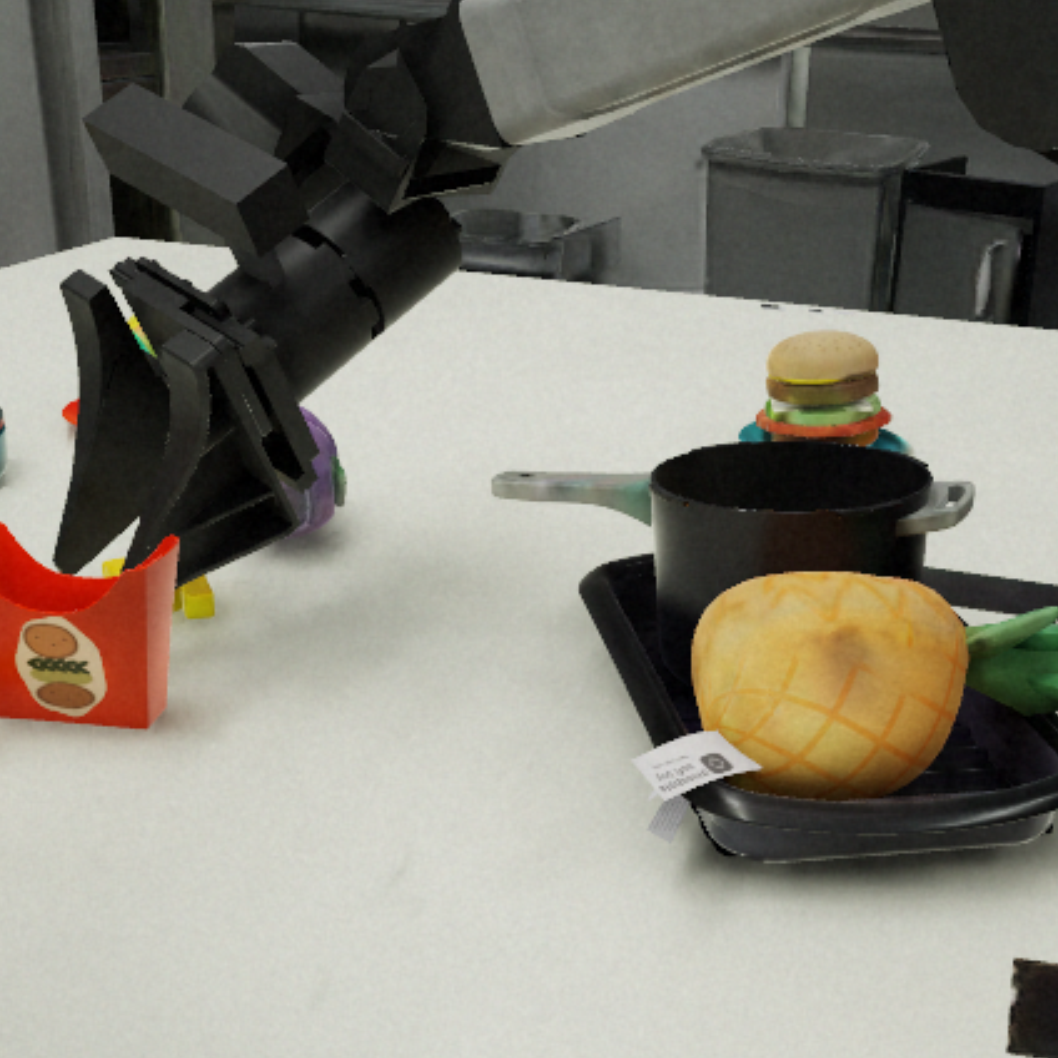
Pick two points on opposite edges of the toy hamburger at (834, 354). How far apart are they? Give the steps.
Physical size ≈ 6.4 cm
Edges: (769, 354), (878, 354)
Size in pixels = 878 − 769 = 109 px
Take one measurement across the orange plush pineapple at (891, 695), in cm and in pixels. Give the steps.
Physical size ≈ 7.3 cm
Edges: (865, 574), (910, 783)
Size in pixels = √((910 − 865)² + (783 − 574)²) = 214 px
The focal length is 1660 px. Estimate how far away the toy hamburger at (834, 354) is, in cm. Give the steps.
Depth = focal length × physical size ÷ size in pixels = 1660 × 6.4 ÷ 109 = 97.5 cm
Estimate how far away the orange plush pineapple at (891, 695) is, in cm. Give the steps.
Depth = focal length × physical size ÷ size in pixels = 1660 × 7.3 ÷ 214 = 56.6 cm
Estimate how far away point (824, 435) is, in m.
0.965
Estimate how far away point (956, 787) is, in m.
0.611
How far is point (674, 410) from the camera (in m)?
1.082
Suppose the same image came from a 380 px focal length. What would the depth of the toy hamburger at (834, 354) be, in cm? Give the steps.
Depth = focal length × physical size ÷ size in pixels = 380 × 6.4 ÷ 109 = 22.3 cm
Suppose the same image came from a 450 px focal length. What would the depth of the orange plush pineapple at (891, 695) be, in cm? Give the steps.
Depth = focal length × physical size ÷ size in pixels = 450 × 7.3 ÷ 214 = 15.4 cm
